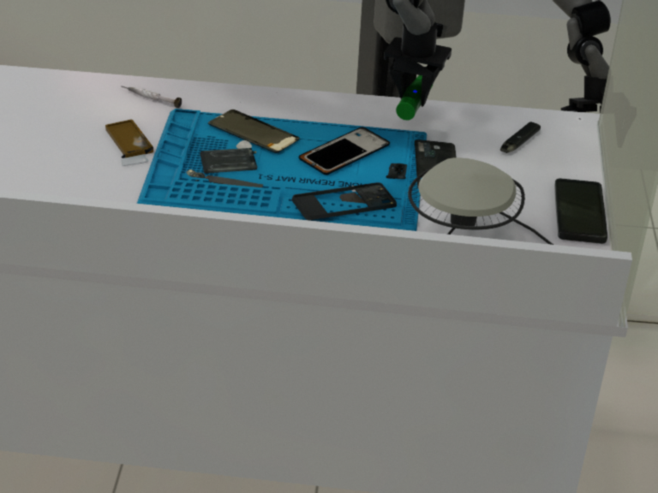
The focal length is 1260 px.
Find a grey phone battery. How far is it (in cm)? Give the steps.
Location: (229, 163)
Edges: (201, 162), (255, 158)
Size in the image = √((255 − 201)² + (162 − 158)²) = 54 px
Physical size ≈ 9.0 cm
Distance from the camera = focal length × physical size / size in the image = 1260 × 9.0 / 54 = 210.0 cm
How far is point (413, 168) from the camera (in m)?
2.114
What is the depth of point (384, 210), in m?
2.005
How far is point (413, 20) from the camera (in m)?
2.045
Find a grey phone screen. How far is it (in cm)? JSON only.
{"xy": [266, 133], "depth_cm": 217.8}
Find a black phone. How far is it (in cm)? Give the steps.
Location: (576, 219)
Edges: (556, 212), (604, 209)
Size in the image = √((604 − 556)² + (212 − 209)²) = 48 px
Physical size ≈ 8.2 cm
Distance from the camera = focal length × physical size / size in the image = 1260 × 8.2 / 48 = 215.2 cm
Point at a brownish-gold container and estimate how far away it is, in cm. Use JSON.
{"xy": [125, 137], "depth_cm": 214.8}
